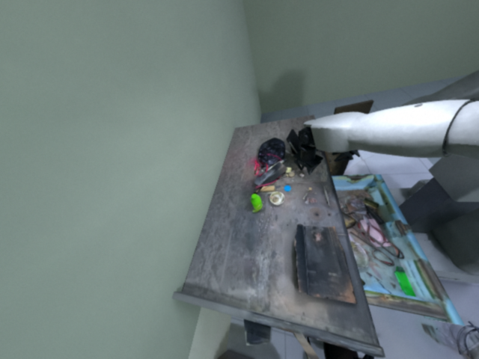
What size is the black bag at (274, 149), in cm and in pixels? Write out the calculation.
Real size ~ 18.8 cm
Edge pixels: (257, 158), (285, 144)
Size in pixels = sqrt((285 - 257)**2 + (158 - 144)**2) = 31 px
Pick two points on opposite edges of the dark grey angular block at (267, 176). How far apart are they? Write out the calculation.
Real size ~ 19.2 cm
Edge pixels: (255, 184), (285, 166)
Size in pixels = sqrt((285 - 255)**2 + (184 - 166)**2) = 35 px
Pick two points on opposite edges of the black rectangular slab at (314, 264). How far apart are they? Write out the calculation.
Real size ~ 16.7 cm
Edge pixels: (296, 266), (347, 261)
Size in pixels = sqrt((347 - 296)**2 + (266 - 261)**2) = 51 px
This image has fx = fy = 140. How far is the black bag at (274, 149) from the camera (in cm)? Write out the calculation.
Distance = focal length * real size / size in pixels = 140 * 18.8 / 31 = 84.9 cm
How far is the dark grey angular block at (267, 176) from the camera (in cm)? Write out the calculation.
Distance = focal length * real size / size in pixels = 140 * 19.2 / 35 = 76.8 cm
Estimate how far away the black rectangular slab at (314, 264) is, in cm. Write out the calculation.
Distance = focal length * real size / size in pixels = 140 * 16.7 / 51 = 45.8 cm
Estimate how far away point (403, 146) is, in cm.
27.9
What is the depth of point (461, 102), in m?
0.229
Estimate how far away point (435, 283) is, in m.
0.411
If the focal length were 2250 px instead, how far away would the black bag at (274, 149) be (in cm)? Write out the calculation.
Distance = focal length * real size / size in pixels = 2250 * 18.8 / 31 = 1364.5 cm
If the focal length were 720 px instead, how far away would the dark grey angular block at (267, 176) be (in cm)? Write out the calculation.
Distance = focal length * real size / size in pixels = 720 * 19.2 / 35 = 395.0 cm
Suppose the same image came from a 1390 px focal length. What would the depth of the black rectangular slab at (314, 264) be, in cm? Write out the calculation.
Distance = focal length * real size / size in pixels = 1390 * 16.7 / 51 = 455.2 cm
